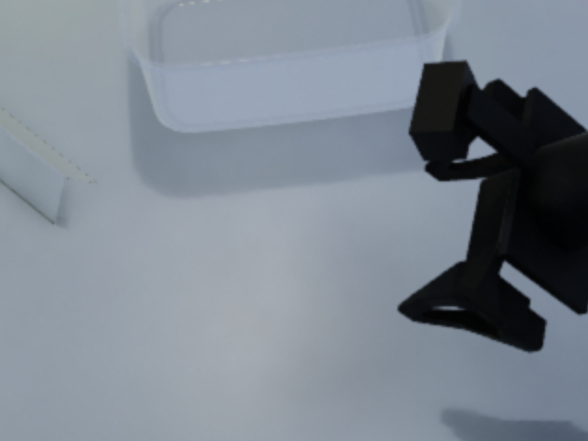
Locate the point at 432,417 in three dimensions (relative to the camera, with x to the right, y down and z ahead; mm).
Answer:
(91, 130, 902)

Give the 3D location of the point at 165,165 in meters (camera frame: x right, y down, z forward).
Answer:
(-0.095, -0.041, 1.009)

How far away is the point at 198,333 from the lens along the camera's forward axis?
3.081 feet

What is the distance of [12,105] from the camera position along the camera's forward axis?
1042 millimetres

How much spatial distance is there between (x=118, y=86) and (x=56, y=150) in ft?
0.233

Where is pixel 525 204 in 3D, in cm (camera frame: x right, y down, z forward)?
(11.6, -0.8, 68.7)

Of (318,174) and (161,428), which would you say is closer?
(161,428)

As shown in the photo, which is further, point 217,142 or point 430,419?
point 217,142

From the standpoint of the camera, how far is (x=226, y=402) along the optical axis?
2.995ft

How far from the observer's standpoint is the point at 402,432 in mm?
897

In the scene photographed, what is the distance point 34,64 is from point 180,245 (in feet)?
0.668

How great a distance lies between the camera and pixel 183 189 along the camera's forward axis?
0.998 m

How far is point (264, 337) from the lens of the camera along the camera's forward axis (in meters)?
0.936

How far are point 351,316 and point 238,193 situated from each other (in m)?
0.129

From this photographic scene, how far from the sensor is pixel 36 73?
105.6cm

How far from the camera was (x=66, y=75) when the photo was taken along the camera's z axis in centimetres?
105.4

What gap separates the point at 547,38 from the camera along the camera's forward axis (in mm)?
1054

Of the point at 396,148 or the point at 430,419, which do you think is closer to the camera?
the point at 430,419

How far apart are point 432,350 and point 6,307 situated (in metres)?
0.297

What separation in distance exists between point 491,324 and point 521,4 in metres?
0.442

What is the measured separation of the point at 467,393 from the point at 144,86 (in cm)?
34.4
